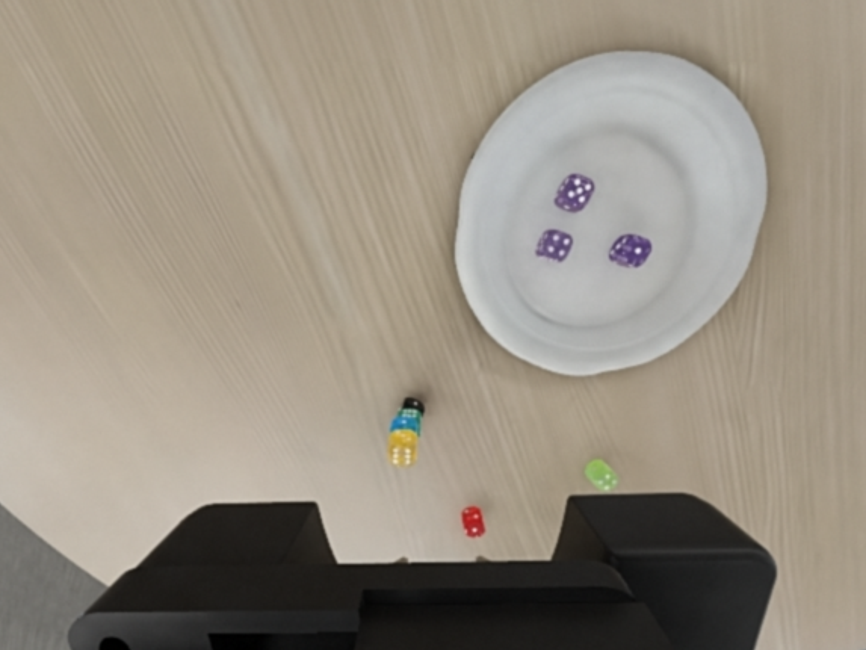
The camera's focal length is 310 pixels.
left or right from the jaws to the white plate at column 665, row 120: Right.
fingertip-to-yellow die at column 398, row 443 lateral offset: Left 21 millimetres.
gripper move toward the purple die at column 555, row 251: Right 60 millimetres, then up 136 millimetres, then forward 63 millimetres.
forward fingertip travel left to the white plate: 71 millimetres.
